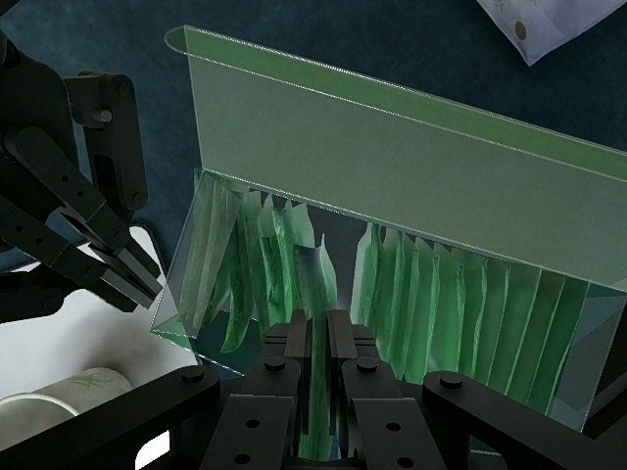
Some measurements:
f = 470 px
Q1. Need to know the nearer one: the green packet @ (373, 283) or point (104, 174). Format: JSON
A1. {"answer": "point (104, 174)"}

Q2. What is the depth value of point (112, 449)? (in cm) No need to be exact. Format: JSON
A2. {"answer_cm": 8}

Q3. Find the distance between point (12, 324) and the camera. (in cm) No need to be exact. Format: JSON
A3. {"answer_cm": 34}

